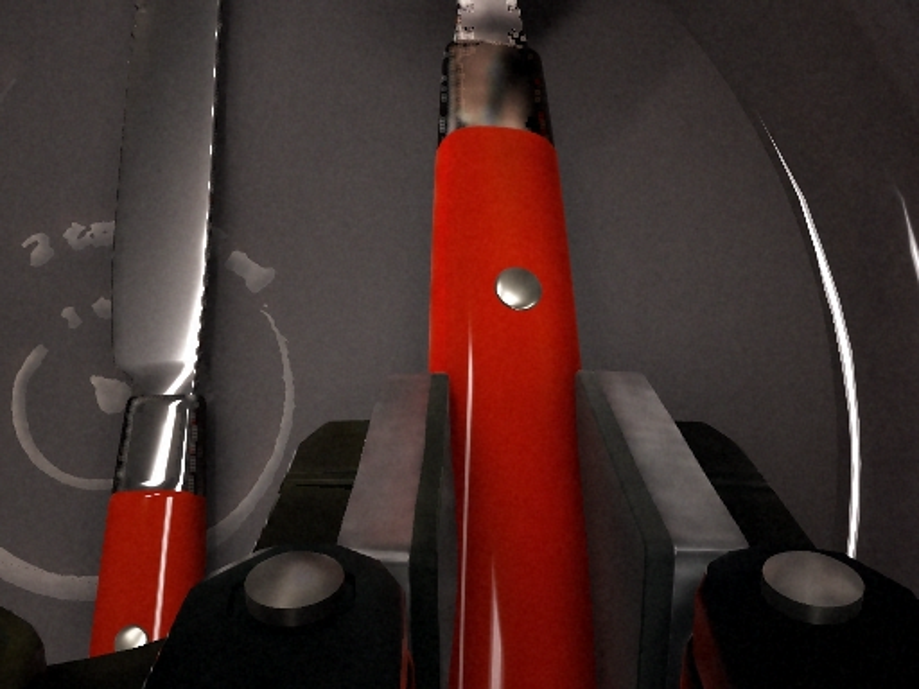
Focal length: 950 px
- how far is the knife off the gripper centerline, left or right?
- Probably 46 millimetres left.
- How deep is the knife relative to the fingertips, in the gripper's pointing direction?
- Roughly 39 millimetres.
